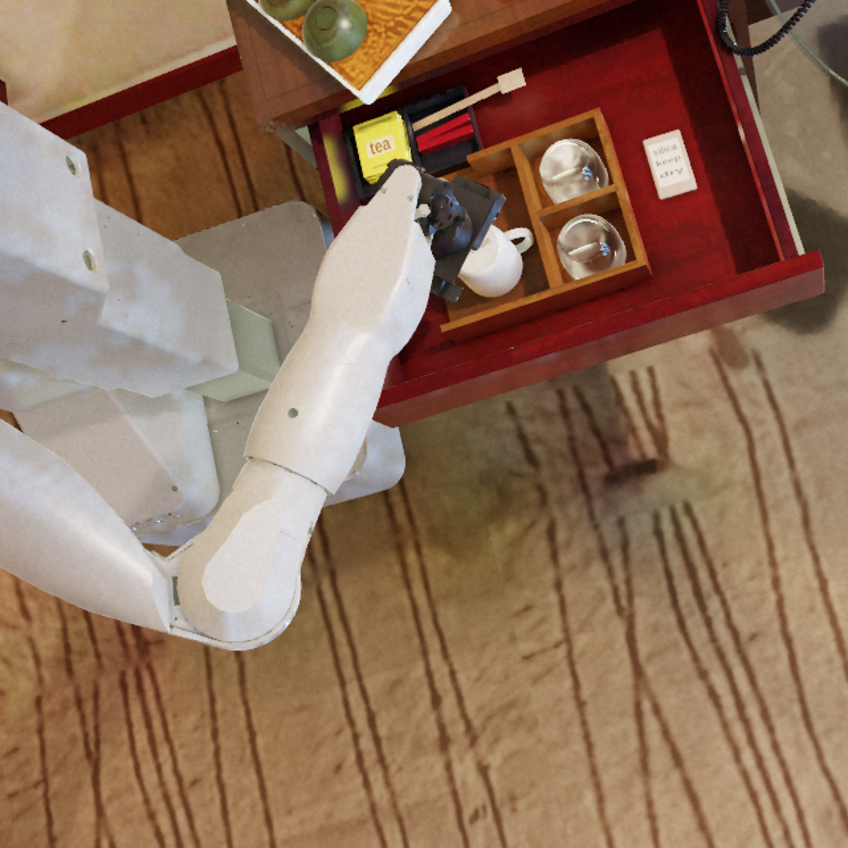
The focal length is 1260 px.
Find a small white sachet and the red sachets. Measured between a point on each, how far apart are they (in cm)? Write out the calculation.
Small white sachet: at (677, 179), depth: about 154.3 cm
Red sachets: at (452, 130), depth: about 162.0 cm
Difference in the image plane: about 28.7 cm
Depth difference = 162.0 - 154.3 = 7.7 cm
Distance = sqrt(difference in the image plane^2 + depth difference^2) = sqrt(28.7^2 + 7.7^2) = 29.7 cm
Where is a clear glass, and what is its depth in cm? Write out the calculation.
Pixel: (575, 162)
Opposite edges: (542, 177), (599, 158)
Span in the image = sqrt((599 - 542)^2 + (177 - 158)^2) = 60 px
Physical span: about 7.3 cm
Depth = focal length * physical span / span in the image = 1260 * 7.3 / 60 = 153.3 cm
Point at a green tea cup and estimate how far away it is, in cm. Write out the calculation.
Pixel: (325, 21)
Opposite edges: (302, 31), (366, 31)
Span in the image = 366 - 302 = 64 px
Physical span: about 7.5 cm
Depth = focal length * physical span / span in the image = 1260 * 7.5 / 64 = 147.7 cm
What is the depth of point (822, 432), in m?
2.122
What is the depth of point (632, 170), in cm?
156.7
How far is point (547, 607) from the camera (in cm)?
220.5
